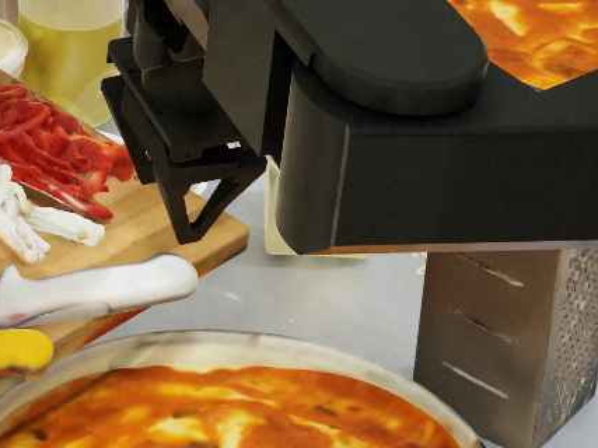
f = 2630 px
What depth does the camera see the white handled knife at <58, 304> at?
Around 1.6 m

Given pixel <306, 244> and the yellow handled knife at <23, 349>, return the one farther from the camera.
The yellow handled knife at <23, 349>

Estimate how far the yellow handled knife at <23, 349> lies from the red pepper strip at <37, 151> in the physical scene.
Around 0.2 m

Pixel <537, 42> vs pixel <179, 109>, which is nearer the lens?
Pixel <179, 109>

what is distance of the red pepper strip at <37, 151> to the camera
Around 1.7 m

